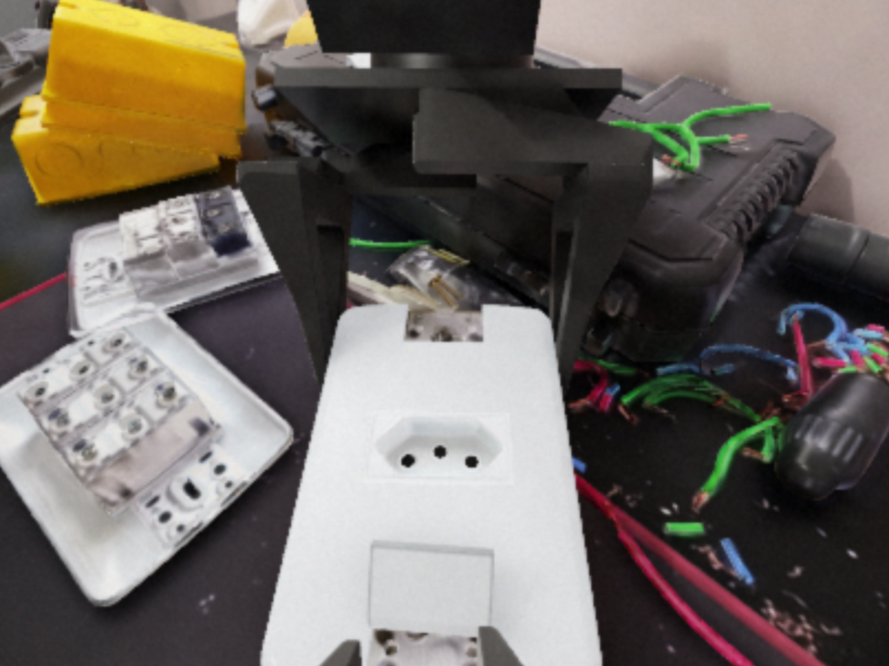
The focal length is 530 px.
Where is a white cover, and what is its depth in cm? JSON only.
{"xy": [420, 572], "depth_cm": 11.7}
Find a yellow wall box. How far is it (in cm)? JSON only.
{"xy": [76, 175], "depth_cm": 32.7}
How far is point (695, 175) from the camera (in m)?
0.24
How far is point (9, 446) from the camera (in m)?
0.21
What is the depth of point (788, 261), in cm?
28.0
